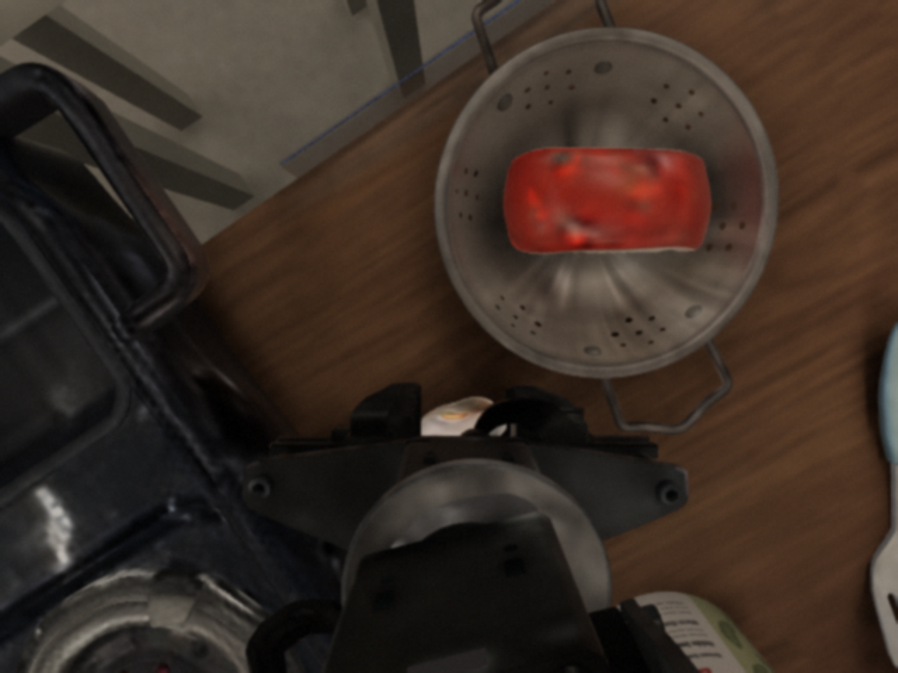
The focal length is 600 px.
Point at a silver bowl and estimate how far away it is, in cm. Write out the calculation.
Position in the image: (630, 77)
Endpoints: (568, 374), (644, 29)
Size in the image = √((644 - 568)² + (374 - 29)²) = 353 px
Physical size ≈ 9.7 cm
Depth = focal length × physical size / size in the image = 600 × 9.7 / 353 = 16.5 cm
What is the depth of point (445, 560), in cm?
7.9
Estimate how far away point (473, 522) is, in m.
0.09
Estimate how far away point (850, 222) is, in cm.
20.4
